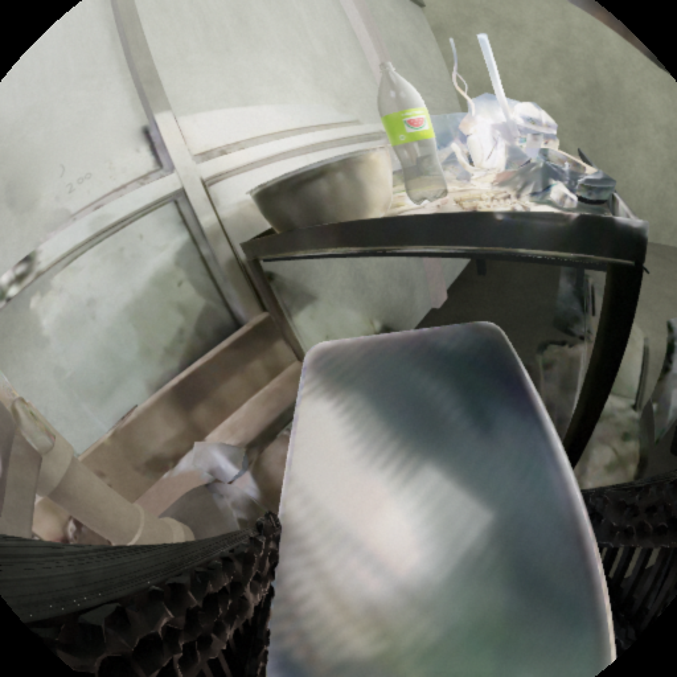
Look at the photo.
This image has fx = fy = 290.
[INFO] distance camera to the clear plastic bottle at (410, 107): 35 cm
[INFO] distance camera to the small grey bag at (224, 463): 40 cm
[INFO] distance camera to pixel (516, 477): 5 cm
